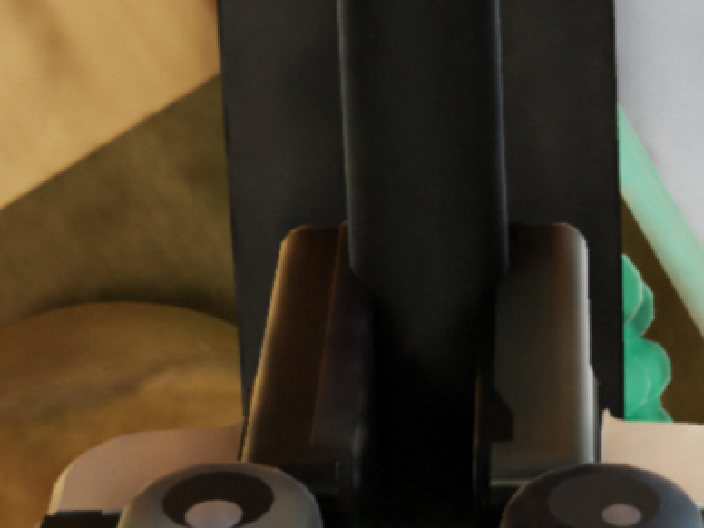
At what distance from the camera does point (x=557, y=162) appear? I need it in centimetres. Roughly 23cm
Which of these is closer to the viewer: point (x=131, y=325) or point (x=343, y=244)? Point (x=343, y=244)
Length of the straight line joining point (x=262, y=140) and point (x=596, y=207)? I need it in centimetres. Roughly 3cm
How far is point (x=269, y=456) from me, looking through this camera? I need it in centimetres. Roughly 16cm
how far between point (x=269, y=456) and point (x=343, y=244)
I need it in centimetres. Roughly 3cm
